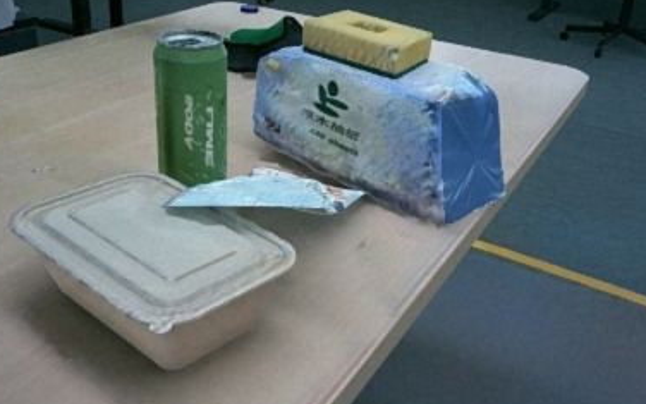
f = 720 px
Give me the depth of the green drink can located at (200, 141). In cm, please. Digits only.

58.1

Estimate, in the real 3D scene, the distance from the snack bag located at (265, 193) to point (296, 98). In cm, please. Digits only.

20.8

Depth of the yellow sponge located at (383, 50) from the viewer, in cm? Digits only.

62.5

which of point (296, 98) and the snack bag located at (265, 193) does the camera see from farther away

point (296, 98)

